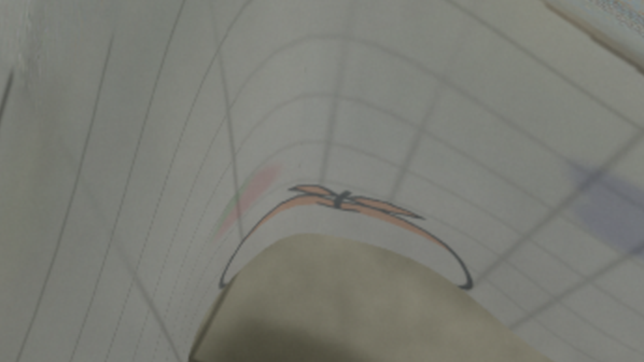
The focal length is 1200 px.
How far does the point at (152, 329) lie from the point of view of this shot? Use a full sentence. The camera is separated from the point at (152, 329) by 50.1 cm.
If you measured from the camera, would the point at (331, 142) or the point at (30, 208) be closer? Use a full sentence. The point at (331, 142) and the point at (30, 208) differ in depth, and the closer of them is the point at (30, 208).
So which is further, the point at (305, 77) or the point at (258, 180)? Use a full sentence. In terms of distance to the camera, between the point at (305, 77) and the point at (258, 180) the larger belongs to the point at (258, 180).
